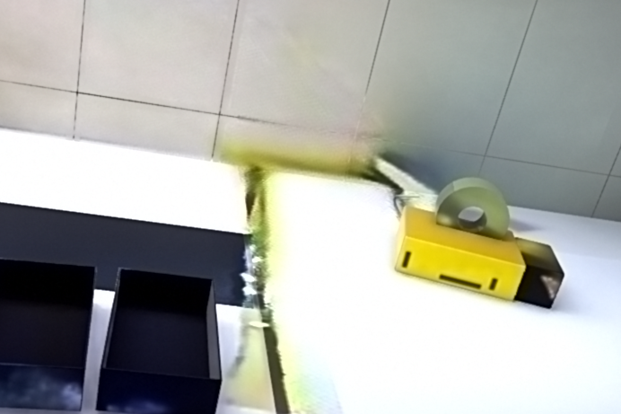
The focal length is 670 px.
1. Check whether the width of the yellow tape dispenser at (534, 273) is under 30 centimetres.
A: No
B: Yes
B
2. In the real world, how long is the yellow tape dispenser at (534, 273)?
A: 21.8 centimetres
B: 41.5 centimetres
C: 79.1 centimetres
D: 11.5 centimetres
A
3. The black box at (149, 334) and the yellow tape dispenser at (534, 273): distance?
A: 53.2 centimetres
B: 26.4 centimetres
A
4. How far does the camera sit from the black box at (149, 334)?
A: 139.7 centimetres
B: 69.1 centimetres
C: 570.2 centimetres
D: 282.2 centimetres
B
